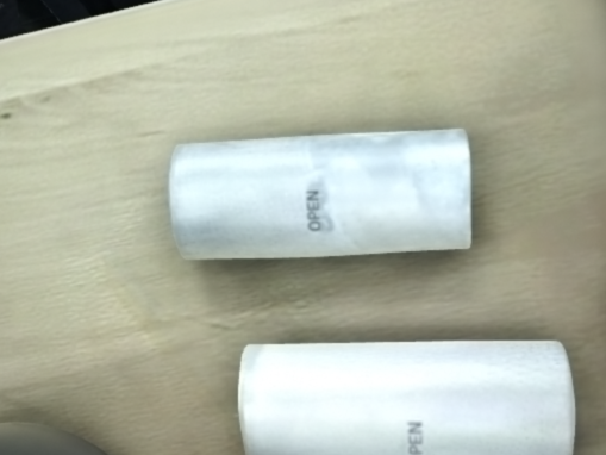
> 10 centimetres: is the surface at (x=324, y=162) farther than that from the camera?
yes
> Tell me the distance between the camera and the white cylinder located at (x=285, y=387).
I'd say 18.3 centimetres.
> Of the surface at (x=270, y=147) and the surface at (x=125, y=67), which is a longer way from the camera?
Farther: the surface at (x=125, y=67)
> Find the depth of the surface at (x=564, y=131).
Around 22.1 centimetres.
> Is it the surface at (x=366, y=88) or the surface at (x=401, y=240) that's farther from the camera?
My answer is the surface at (x=366, y=88).
> What's the z-distance of the surface at (x=539, y=170) from the camera?
The camera is 21.9 centimetres from the surface at (x=539, y=170).
